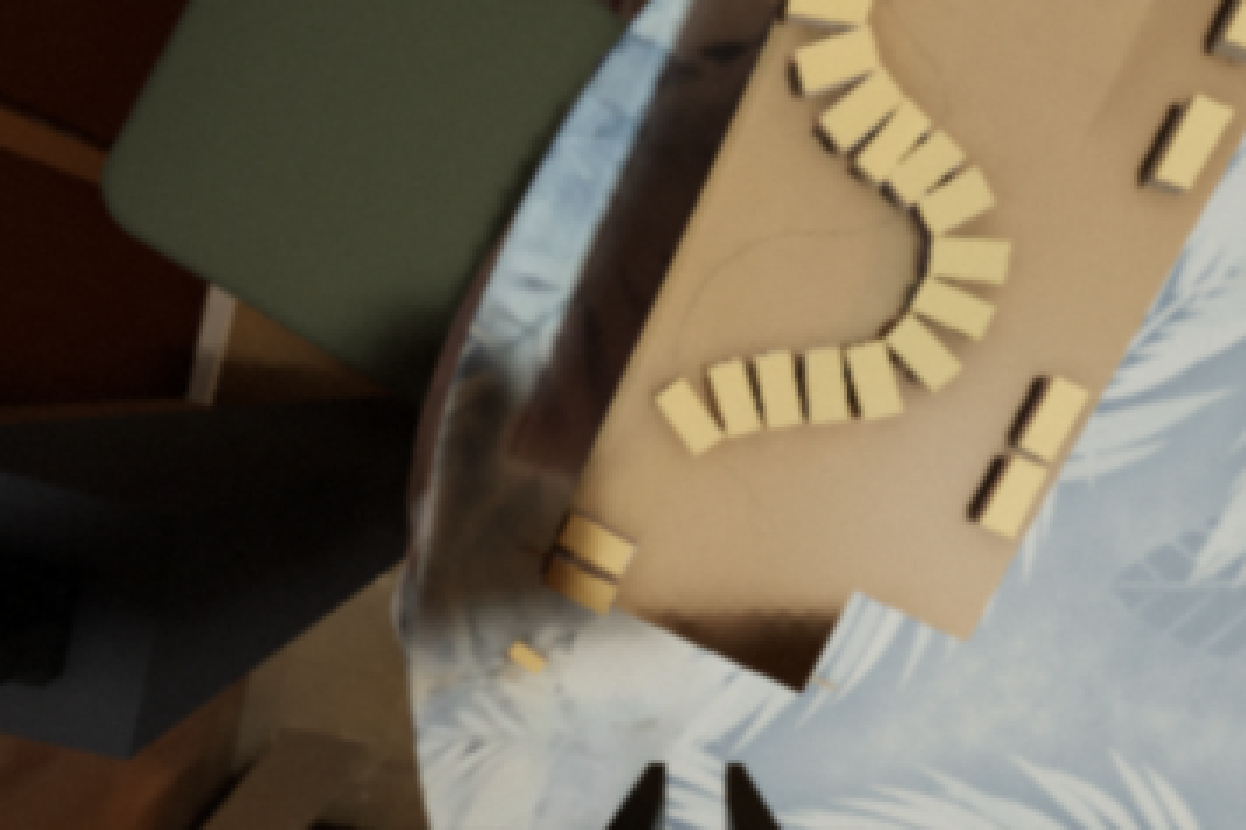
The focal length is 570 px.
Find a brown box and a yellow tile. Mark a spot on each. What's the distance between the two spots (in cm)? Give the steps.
Brown box: pixel (1128, 26), depth ≈ 13.7 cm
Yellow tile: pixel (824, 57), depth ≈ 13.7 cm
Gap across the image ≈ 7.4 cm
Depth gap = 13.7 − 13.7 = 0.0 cm
Straight-line distance = √(gap across the image² + depth gap²) = √(7.4² + 0.0²) = 7.4 cm
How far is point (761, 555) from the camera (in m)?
0.157
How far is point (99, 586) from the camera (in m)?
0.289
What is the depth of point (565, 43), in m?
0.533
